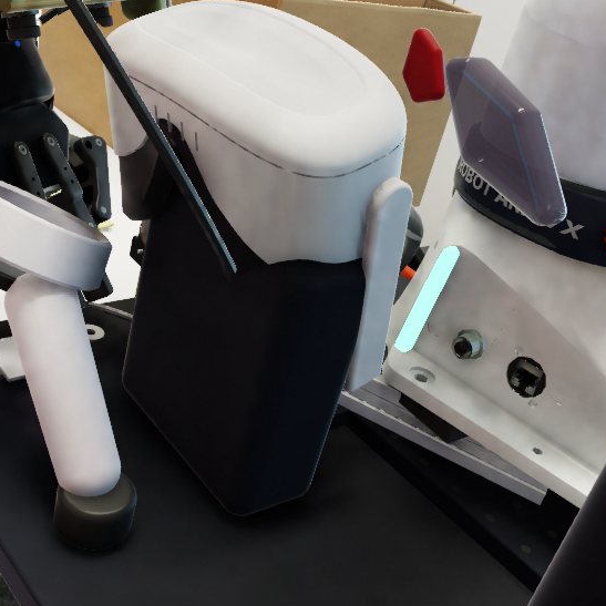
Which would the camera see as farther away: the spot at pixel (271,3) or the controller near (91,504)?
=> The spot at pixel (271,3), by depth.
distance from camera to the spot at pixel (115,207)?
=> The spot at pixel (115,207) sits about 0.989 m away.
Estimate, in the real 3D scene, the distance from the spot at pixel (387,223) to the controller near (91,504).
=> It comes to 0.188 m.
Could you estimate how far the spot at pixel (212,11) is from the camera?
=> The camera is 0.429 m from the spot at pixel (212,11).
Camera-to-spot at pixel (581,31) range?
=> That's 0.443 m.
